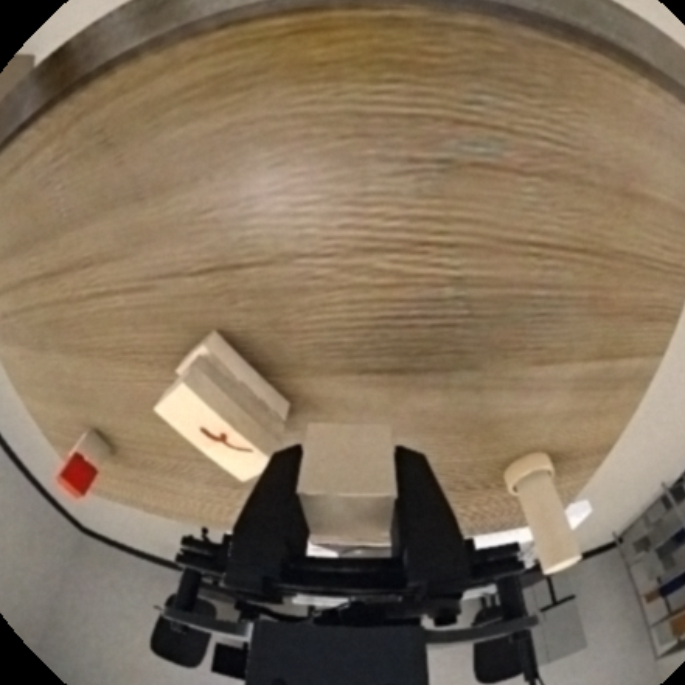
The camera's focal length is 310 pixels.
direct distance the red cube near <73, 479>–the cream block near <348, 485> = 26.7 cm
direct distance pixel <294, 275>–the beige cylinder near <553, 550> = 22.7 cm
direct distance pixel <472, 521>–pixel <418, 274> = 25.9 cm
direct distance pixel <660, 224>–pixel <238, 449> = 26.2 cm
